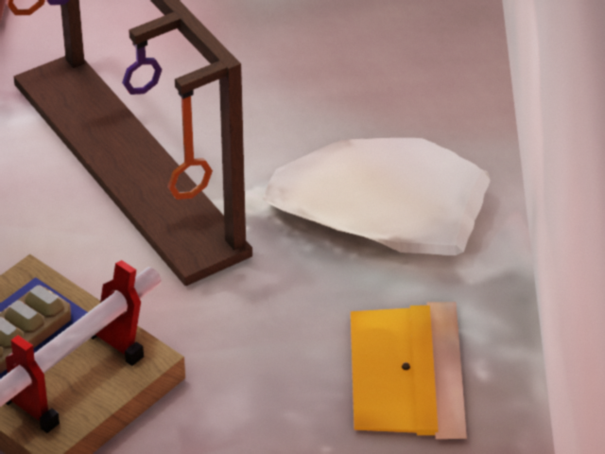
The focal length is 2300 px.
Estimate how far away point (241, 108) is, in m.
2.438
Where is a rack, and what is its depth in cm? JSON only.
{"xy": [211, 243], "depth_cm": 258.1}
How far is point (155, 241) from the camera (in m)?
2.583
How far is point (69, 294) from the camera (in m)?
2.496
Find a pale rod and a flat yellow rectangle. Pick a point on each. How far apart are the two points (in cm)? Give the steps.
Pale rod: at (69, 338), depth ~ 235.5 cm
Flat yellow rectangle: at (392, 355), depth ~ 247.1 cm
Difference in the image plane ~ 33.6 cm
Depth difference = 247.1 - 235.5 = 11.6 cm
Straight-line distance = sqrt(difference in the image plane**2 + depth difference**2) = sqrt(33.6**2 + 11.6**2) = 35.5 cm
